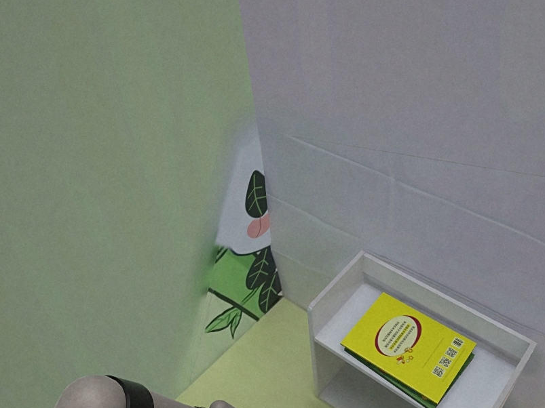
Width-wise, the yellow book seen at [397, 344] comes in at 22 cm.
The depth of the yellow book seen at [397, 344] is 104 cm.
